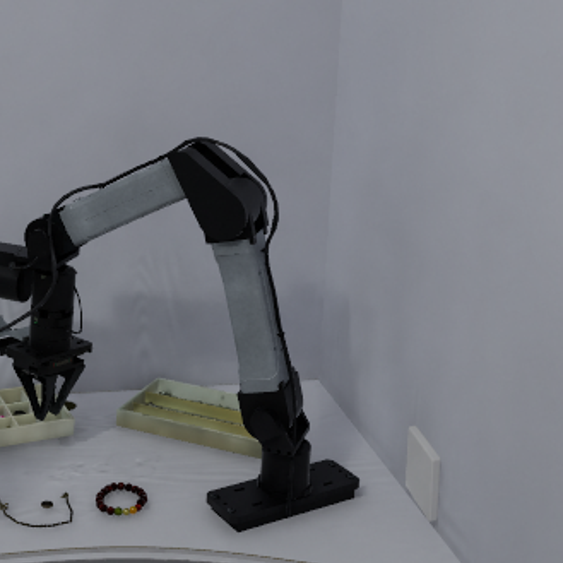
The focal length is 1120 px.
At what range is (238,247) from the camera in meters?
1.355

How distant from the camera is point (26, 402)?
166.0 centimetres

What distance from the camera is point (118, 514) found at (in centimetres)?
141.3

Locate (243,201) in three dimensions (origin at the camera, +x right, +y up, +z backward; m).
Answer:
(-0.045, 0.096, -1.333)

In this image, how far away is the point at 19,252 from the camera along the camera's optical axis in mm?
1469

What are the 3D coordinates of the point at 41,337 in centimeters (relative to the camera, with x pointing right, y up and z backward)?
(-31.6, -7.4, -147.1)

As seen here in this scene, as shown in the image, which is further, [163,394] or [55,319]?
[163,394]

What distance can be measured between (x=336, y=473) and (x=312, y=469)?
32mm

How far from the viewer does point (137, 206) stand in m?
1.389

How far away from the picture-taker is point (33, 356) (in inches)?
57.16

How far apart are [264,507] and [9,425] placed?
16.64 inches

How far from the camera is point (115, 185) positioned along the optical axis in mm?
1393

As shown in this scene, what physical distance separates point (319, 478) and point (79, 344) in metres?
0.363

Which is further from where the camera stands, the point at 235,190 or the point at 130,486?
the point at 130,486

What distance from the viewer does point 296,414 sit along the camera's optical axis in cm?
143.7

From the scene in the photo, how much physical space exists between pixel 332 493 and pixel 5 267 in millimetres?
517

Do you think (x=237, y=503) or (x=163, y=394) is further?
(x=163, y=394)
